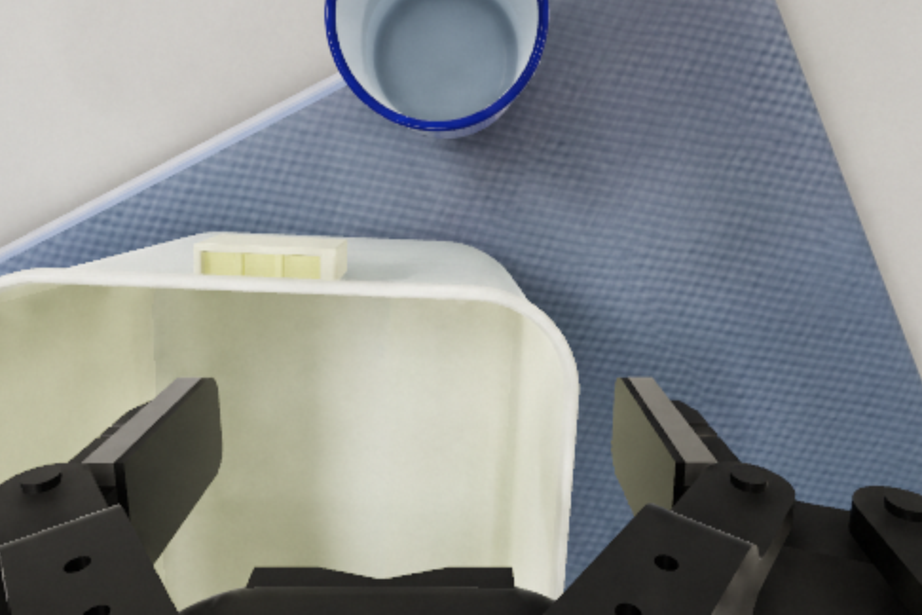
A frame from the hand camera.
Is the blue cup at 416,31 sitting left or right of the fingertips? left
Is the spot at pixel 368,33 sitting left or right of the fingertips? left
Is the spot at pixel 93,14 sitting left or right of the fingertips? left
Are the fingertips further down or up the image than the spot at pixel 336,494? up
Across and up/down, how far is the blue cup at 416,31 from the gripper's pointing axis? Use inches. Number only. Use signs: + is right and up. (-0.4, 4.1)
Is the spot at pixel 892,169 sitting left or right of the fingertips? right
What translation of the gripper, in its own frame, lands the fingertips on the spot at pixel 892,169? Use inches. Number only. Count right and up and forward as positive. (9.1, 1.6, 7.5)
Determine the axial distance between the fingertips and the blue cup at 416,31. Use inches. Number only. 6.6
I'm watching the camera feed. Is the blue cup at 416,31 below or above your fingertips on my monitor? above
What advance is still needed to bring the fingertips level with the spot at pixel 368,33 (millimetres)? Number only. 144
